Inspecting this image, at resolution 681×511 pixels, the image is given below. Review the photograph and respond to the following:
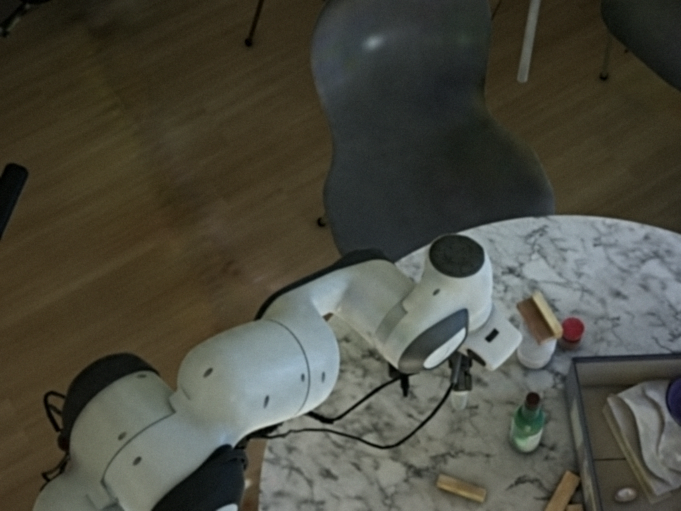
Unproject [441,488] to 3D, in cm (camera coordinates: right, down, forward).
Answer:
(16.0, 36.9, 161.5)

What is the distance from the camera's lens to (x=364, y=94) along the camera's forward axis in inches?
91.36

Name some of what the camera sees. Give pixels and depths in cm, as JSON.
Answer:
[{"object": "green bottle", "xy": [533, 422], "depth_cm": 154.1}, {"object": "wooden block", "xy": [539, 299], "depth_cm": 159.6}, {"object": "wavy white sheet", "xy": [649, 456], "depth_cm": 155.0}]

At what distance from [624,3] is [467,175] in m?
0.584

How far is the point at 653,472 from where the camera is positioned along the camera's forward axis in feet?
5.048

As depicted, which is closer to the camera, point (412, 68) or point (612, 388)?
point (612, 388)

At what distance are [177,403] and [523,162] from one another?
56.85 inches

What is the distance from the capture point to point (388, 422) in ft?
5.510

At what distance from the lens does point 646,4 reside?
2434 millimetres

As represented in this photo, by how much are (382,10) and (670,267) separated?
827 mm

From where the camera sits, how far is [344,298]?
1.278 m

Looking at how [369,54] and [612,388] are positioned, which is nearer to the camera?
[612,388]

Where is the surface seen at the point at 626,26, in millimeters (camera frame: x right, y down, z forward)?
(676, -543, 2410)

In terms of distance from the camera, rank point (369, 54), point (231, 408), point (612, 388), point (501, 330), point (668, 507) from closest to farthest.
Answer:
1. point (231, 408)
2. point (501, 330)
3. point (668, 507)
4. point (612, 388)
5. point (369, 54)

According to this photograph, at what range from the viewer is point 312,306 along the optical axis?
114.8cm

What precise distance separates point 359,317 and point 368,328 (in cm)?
1.9

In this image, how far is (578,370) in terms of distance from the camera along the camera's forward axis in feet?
5.338

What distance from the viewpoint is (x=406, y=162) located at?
2.388m
